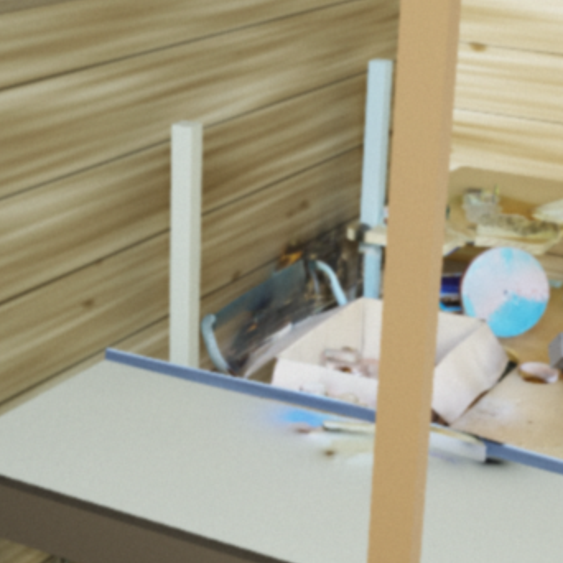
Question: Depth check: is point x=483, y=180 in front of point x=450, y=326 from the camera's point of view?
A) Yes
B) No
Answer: B

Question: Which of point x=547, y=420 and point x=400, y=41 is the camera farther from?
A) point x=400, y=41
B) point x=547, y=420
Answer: B

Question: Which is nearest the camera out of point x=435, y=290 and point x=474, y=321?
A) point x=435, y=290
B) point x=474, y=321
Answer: A

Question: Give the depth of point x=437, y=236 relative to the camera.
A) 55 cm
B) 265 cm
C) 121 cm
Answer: C

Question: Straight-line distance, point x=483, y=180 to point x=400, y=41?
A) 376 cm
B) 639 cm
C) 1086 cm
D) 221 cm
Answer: D

